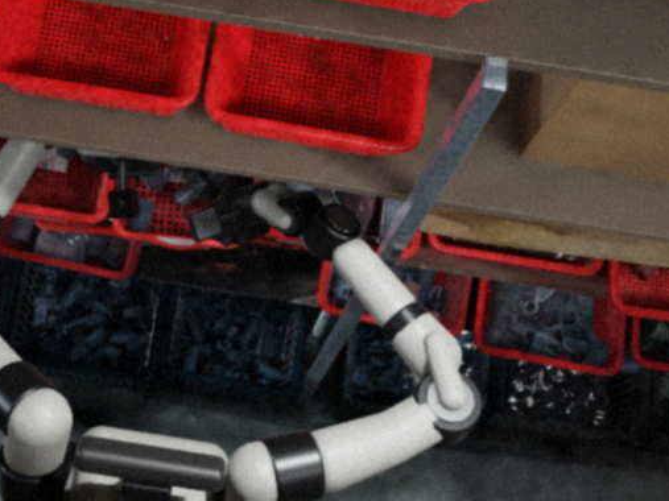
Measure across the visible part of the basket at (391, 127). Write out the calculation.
Physical size ≈ 28.4 cm
Opposite edges: (207, 75), (425, 110)
Size in the image = √((425 - 207)² + (110 - 75)²) = 221 px
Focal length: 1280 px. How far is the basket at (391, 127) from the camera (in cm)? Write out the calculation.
Distance from the camera = focal length × physical size / size in the image = 1280 × 28.4 / 221 = 164.5 cm
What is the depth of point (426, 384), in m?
1.639
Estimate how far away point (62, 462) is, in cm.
165.1
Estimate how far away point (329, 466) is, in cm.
156.8
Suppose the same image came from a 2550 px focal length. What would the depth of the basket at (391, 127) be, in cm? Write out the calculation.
Distance from the camera = focal length × physical size / size in the image = 2550 × 28.4 / 221 = 327.7 cm
